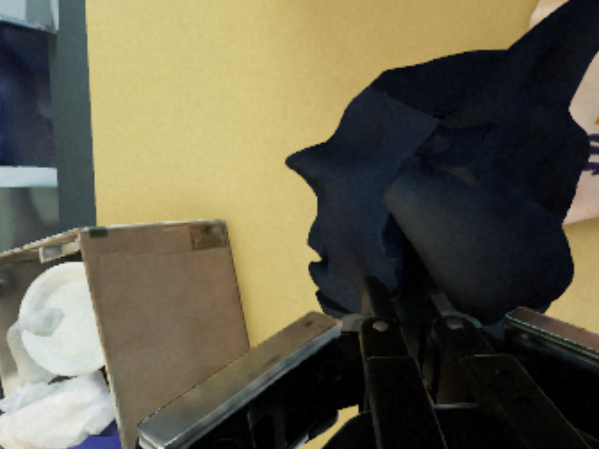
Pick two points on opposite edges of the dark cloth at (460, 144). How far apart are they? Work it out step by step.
Real span ≈ 13.7 cm
Edge pixels: (335, 130), (588, 160)
Apparent span = √((588 − 335)² + (160 − 130)²) = 255 px
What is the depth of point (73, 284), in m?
0.707
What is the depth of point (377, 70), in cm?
59.9
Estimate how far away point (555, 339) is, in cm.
11.3
